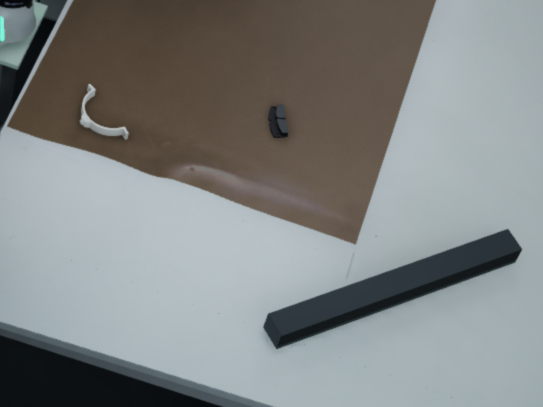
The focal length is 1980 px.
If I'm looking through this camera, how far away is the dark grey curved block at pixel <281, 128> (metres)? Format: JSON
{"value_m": 4.48}
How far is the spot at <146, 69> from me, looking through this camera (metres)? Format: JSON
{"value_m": 4.54}
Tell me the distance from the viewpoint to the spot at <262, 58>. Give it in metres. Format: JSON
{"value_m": 4.62}
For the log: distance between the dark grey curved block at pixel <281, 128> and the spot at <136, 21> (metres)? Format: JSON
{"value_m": 0.44}
